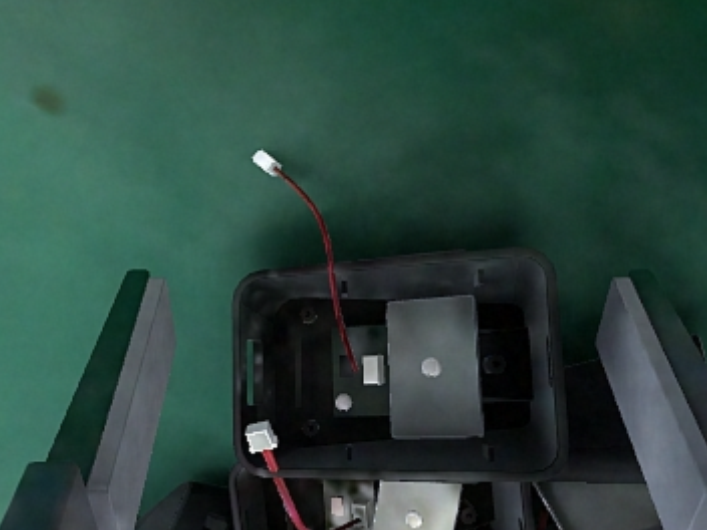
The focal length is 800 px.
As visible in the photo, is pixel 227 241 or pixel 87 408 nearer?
pixel 87 408

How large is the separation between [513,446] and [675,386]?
0.039 m

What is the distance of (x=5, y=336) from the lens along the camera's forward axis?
0.624 ft

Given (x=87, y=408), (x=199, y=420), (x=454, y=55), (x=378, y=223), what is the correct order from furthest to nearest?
(x=199, y=420), (x=378, y=223), (x=454, y=55), (x=87, y=408)

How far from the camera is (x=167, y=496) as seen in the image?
22.0 cm

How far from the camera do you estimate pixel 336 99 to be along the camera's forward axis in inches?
6.06

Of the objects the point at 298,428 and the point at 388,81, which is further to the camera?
the point at 298,428

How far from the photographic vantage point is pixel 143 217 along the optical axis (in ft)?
0.558

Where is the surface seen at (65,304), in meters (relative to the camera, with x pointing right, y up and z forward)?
(-0.066, -0.009, 0.184)

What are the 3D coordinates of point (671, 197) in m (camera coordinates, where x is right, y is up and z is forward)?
(0.065, 0.014, 0.166)

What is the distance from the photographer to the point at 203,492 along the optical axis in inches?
8.32

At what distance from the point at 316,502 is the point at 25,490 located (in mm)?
102

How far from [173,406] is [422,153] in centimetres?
9.3

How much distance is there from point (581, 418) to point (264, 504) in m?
0.077

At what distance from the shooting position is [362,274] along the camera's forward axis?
0.159 meters

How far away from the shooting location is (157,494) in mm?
224

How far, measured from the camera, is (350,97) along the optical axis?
15.4 centimetres

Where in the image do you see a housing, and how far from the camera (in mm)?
[378,394], 169 mm
